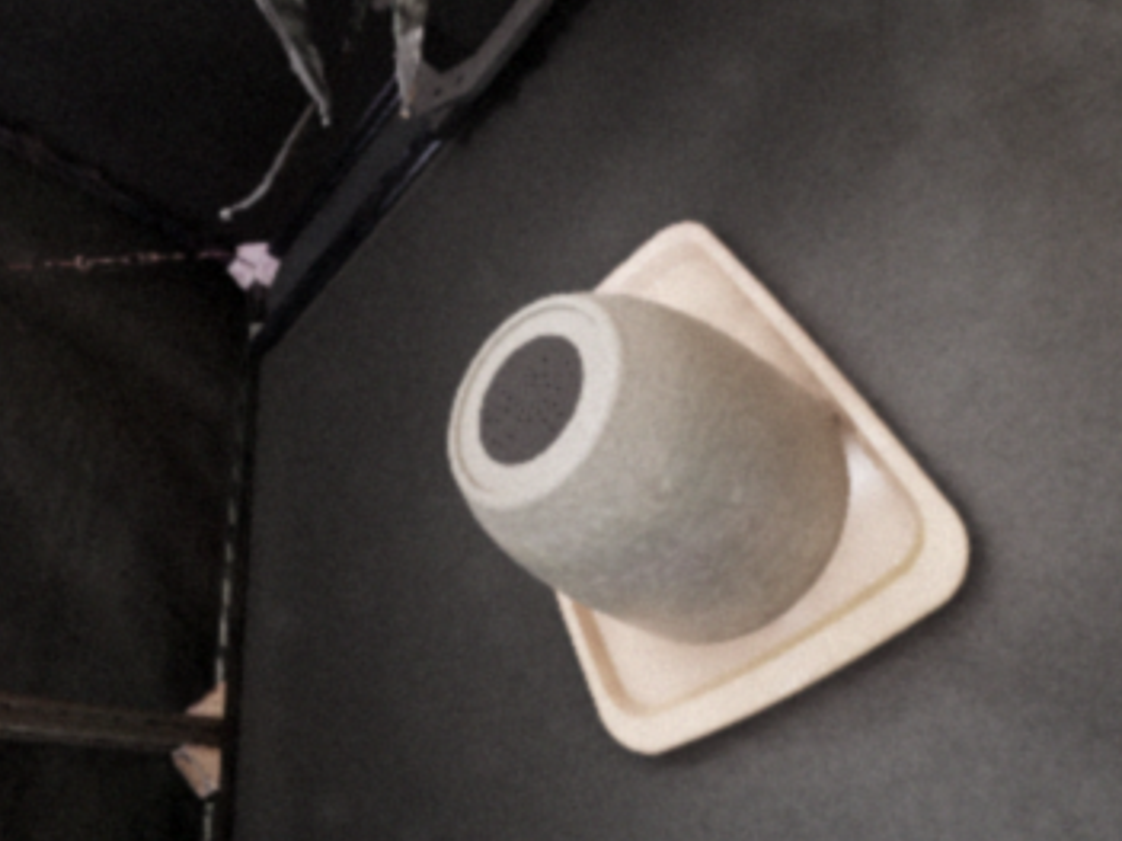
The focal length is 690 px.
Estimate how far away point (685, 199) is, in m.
0.376
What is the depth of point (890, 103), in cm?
30.4
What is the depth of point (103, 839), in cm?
42.8
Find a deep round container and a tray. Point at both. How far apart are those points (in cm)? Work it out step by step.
Deep round container: at (608, 468), depth ≈ 20.3 cm
Tray: at (679, 701), depth ≈ 26.2 cm
Difference in the image plane ≈ 10.0 cm
Depth difference = 26.2 − 20.3 = 5.9 cm
Distance = √(difference in the image plane² + depth difference²) = √(10.0² + 5.9²) = 11.6 cm
